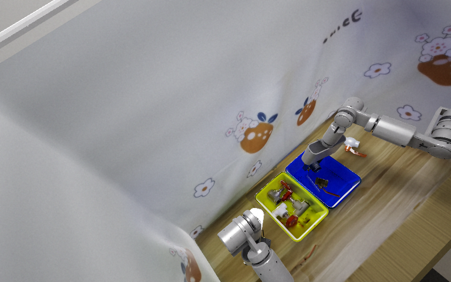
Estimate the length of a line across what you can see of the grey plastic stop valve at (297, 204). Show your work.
Physical size ≈ 10.6 cm
Opposite edges: (285, 193), (304, 211)
Apparent size = sqrt((304 - 285)^2 + (211 - 193)^2) = 26 px
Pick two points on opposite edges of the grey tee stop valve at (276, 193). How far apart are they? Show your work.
Physical size ≈ 10.1 cm
Opposite edges: (270, 200), (287, 183)
Apparent size = sqrt((287 - 270)^2 + (200 - 183)^2) = 24 px
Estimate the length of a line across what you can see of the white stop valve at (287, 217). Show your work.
Physical size ≈ 9.6 cm
Opposite edges: (277, 207), (294, 224)
Apparent size = sqrt((294 - 277)^2 + (224 - 207)^2) = 24 px
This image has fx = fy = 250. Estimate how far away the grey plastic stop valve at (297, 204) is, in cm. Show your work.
Depth = focal length * physical size / apparent size = 250 * 10.6 / 26 = 101.9 cm
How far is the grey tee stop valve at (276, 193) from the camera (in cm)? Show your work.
Depth = focal length * physical size / apparent size = 250 * 10.1 / 24 = 105.2 cm
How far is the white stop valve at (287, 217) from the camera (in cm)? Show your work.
Depth = focal length * physical size / apparent size = 250 * 9.6 / 24 = 100.0 cm
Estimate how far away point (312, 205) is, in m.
1.028
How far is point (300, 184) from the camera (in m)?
1.038
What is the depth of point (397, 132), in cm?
73.4
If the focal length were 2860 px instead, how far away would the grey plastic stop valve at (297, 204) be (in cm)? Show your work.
Depth = focal length * physical size / apparent size = 2860 * 10.6 / 26 = 1166.0 cm
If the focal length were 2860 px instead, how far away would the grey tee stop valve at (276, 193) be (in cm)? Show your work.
Depth = focal length * physical size / apparent size = 2860 * 10.1 / 24 = 1203.6 cm
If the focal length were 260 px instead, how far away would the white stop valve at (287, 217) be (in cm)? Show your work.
Depth = focal length * physical size / apparent size = 260 * 9.6 / 24 = 104.0 cm
